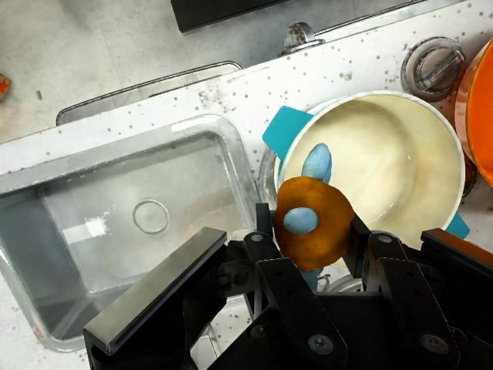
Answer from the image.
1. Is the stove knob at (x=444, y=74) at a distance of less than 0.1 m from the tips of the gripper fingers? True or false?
false
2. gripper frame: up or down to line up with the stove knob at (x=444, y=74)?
up
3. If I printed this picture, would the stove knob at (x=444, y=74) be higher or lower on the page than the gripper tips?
higher
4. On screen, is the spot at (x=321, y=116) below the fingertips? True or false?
false
